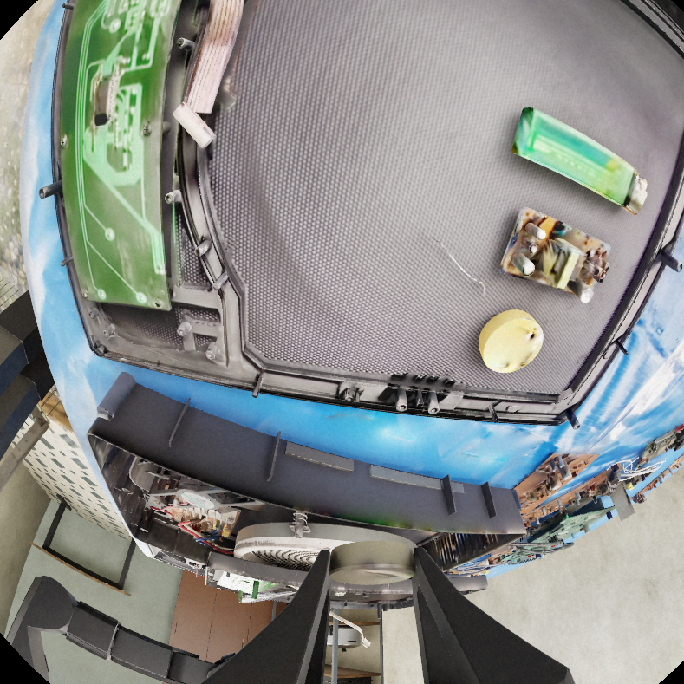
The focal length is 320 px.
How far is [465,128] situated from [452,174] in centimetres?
2.3

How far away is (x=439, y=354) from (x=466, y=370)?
0.99 inches

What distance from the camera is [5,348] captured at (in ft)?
0.866

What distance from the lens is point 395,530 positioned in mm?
350

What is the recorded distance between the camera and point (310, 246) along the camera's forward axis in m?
0.147

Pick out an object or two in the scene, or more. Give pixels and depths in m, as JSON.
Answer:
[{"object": "yellow disc", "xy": [501, 355], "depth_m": 0.165}, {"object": "green lighter", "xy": [538, 139], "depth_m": 0.096}, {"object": "small brown circuit board", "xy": [543, 251], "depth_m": 0.132}]

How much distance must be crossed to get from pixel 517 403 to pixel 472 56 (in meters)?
0.217

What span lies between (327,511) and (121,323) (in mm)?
188

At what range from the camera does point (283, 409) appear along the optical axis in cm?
22.5

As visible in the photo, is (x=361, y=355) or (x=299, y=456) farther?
(x=299, y=456)

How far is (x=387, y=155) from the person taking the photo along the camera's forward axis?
119 mm

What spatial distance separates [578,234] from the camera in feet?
0.407

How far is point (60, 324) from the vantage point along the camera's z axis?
18.7cm

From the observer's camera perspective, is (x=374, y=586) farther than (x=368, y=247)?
Yes

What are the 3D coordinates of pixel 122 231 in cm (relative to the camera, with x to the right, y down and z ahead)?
(-11.0, -5.4, 12.6)

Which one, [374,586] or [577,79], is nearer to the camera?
[577,79]

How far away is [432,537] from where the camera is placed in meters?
0.363

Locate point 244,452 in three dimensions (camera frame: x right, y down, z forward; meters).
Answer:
(-0.068, 0.077, 0.206)
